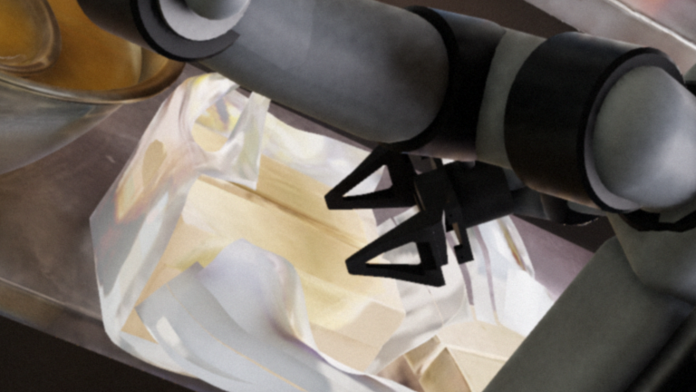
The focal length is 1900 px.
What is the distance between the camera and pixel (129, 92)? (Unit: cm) About 154.0 cm.
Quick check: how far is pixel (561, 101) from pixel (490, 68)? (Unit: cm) Best guess: 7.3 cm.
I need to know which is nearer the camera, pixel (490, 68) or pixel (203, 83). Pixel (490, 68) is nearer the lens.
